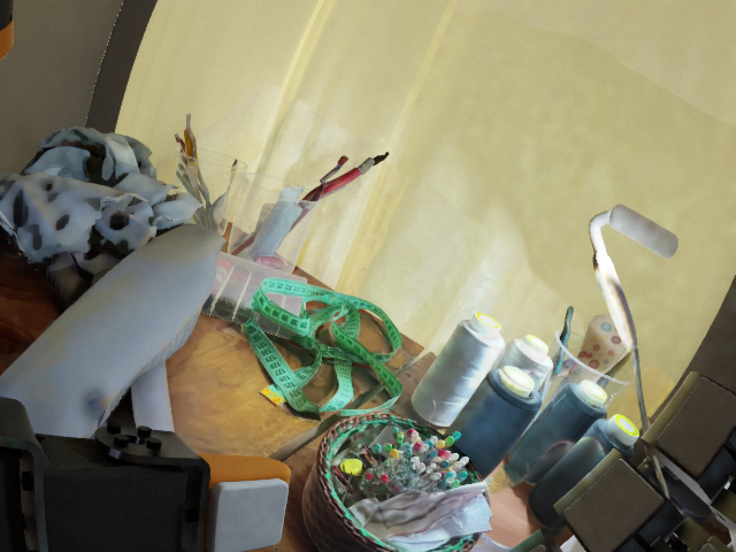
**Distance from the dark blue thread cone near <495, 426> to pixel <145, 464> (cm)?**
22.7 cm.

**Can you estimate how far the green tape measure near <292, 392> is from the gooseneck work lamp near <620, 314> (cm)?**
29.8 cm.

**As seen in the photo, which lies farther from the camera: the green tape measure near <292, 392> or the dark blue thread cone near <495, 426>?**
The green tape measure.

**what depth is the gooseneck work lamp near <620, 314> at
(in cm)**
27.3 cm.

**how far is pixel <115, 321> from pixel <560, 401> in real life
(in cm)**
35.8 cm.

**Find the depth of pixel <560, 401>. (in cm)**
27.5 cm.

